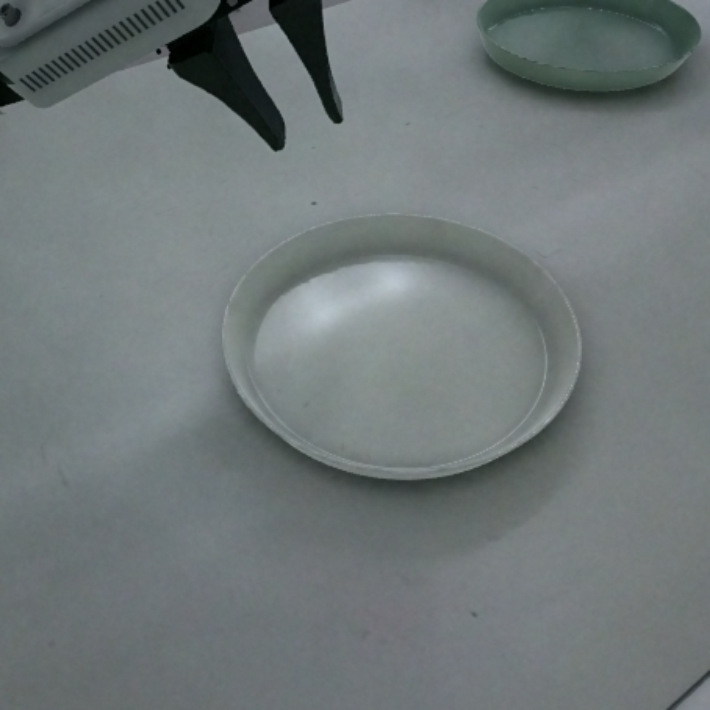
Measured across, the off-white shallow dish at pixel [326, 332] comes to 18.4 cm.
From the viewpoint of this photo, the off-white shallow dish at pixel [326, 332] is 37.2 cm away.
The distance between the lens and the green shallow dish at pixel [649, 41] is 58.8 cm.
